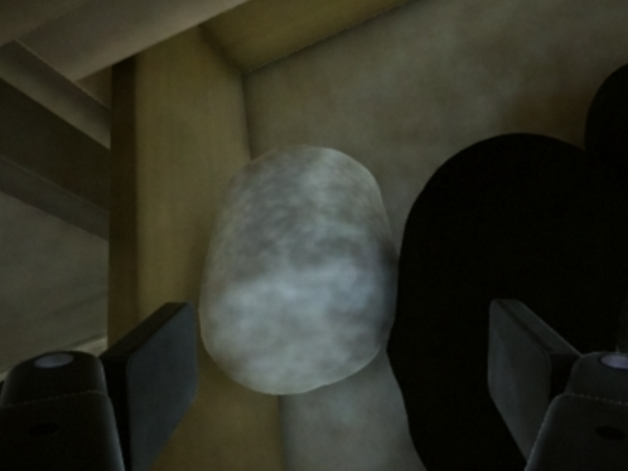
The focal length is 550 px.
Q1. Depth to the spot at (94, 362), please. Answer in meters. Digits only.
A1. 0.078

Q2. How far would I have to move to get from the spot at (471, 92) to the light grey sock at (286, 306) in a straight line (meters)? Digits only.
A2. 0.141

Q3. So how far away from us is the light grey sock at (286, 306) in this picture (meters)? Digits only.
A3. 0.169

